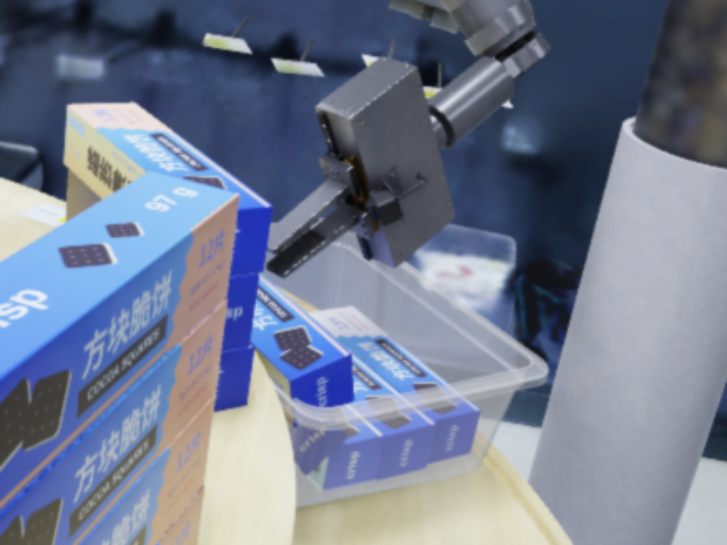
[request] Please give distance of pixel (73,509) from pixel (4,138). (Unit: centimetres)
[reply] 225.2cm or so.
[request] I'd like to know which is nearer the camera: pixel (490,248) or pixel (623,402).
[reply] That would be pixel (623,402).
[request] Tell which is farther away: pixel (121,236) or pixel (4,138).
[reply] The more distant is pixel (4,138).
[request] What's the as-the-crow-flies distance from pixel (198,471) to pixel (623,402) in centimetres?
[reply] I get 59.7cm.
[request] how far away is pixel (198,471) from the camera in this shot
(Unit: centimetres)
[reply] Estimated at 58.6cm.
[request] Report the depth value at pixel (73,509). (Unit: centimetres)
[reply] Roughly 44.1cm from the viewpoint.
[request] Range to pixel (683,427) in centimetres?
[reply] Estimated at 109.2cm.
